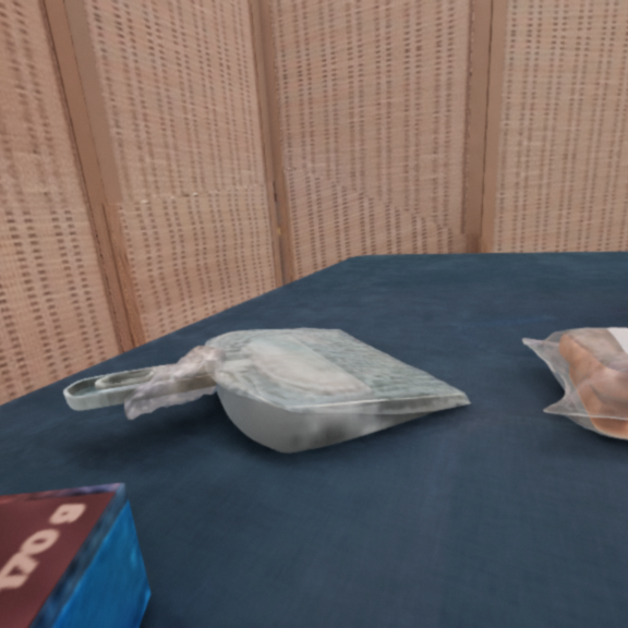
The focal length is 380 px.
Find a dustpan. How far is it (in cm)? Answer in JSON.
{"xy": [299, 382], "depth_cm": 19.4}
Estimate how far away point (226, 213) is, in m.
0.912
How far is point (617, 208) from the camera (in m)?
0.952
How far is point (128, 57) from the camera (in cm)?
67.8
